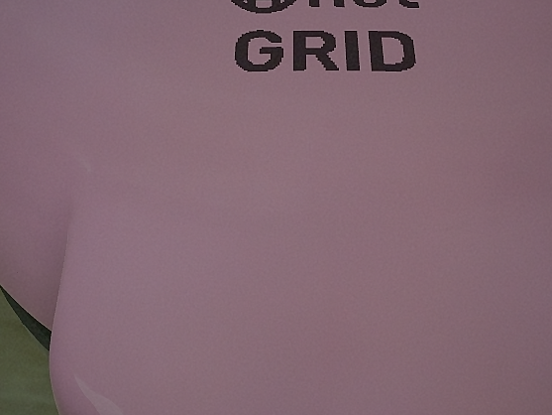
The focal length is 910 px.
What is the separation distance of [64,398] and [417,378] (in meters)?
0.037

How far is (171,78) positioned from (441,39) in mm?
35

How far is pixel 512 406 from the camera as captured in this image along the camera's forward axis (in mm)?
92

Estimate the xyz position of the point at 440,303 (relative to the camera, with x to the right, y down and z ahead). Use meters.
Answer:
(0.018, 0.010, 0.098)

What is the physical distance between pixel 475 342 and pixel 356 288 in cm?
1.4

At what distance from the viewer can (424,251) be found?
10.2 cm

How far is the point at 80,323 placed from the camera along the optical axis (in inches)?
3.91

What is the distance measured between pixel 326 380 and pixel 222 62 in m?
0.045

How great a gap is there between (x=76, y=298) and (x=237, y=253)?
0.72 inches

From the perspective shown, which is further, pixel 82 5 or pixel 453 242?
pixel 82 5

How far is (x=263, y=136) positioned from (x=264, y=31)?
0.059ft

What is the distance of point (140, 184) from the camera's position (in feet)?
0.357

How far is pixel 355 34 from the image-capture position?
0.119 metres

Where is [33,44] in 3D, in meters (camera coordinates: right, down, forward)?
(-0.033, -0.022, 0.125)

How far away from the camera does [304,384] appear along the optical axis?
93 millimetres

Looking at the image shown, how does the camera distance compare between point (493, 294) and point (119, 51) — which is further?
point (119, 51)

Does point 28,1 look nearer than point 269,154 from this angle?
No

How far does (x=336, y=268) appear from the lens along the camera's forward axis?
10.1 centimetres

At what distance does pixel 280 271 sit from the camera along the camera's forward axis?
0.331 feet

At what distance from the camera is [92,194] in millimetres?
110

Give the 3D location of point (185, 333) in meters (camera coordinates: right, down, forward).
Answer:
(-0.010, 0.013, 0.097)
